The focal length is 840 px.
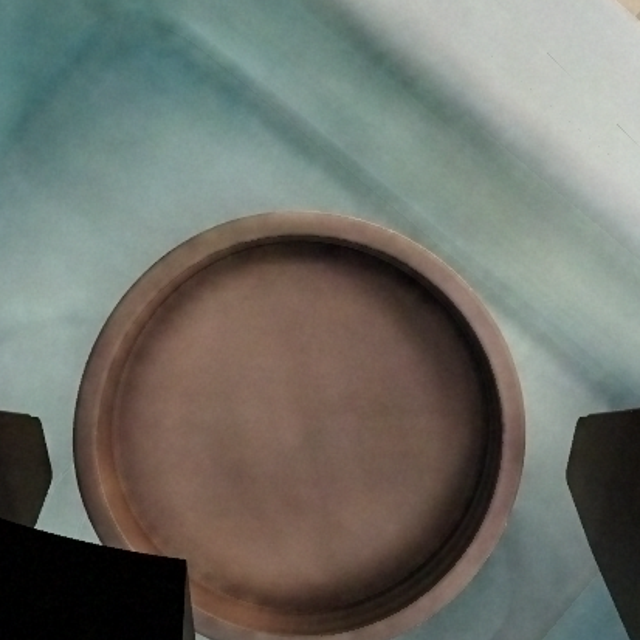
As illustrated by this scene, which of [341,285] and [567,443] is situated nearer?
[341,285]

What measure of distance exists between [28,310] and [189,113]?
5.4cm

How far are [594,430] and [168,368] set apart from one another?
62mm

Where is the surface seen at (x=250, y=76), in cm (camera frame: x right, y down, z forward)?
(-1.4, -5.0, 17.2)

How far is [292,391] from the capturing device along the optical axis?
13.0 centimetres

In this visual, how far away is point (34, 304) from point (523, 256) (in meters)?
0.101

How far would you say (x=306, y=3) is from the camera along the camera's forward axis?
0.128 meters

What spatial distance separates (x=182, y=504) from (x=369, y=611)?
33 millimetres

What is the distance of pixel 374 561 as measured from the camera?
13.2cm

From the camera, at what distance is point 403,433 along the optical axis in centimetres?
13.0

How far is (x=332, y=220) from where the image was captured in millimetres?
121

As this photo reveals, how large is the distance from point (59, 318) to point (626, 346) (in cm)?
11.5

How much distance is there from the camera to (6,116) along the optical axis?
169 mm

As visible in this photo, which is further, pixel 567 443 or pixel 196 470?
pixel 567 443

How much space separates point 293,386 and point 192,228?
0.062 m

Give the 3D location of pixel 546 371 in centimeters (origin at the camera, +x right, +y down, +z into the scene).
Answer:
(4.8, 1.1, 18.1)

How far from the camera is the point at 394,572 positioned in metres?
0.132

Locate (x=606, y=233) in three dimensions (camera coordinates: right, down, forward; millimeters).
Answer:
(43, -13, 128)

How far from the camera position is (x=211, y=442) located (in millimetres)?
130

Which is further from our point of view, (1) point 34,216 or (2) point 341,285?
(1) point 34,216

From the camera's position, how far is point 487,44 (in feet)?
0.403
